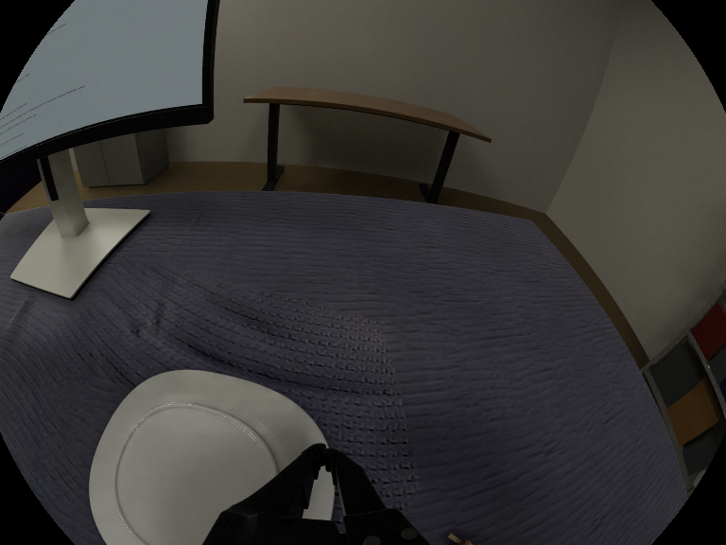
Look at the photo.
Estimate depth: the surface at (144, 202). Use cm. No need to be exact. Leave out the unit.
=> 36
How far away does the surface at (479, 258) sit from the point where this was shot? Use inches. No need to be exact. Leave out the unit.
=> 16
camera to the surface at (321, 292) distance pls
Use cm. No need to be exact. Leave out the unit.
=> 29
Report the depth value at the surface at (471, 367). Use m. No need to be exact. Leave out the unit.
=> 0.25
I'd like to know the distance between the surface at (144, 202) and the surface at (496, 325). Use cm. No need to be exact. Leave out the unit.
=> 58
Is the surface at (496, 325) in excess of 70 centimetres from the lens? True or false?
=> False
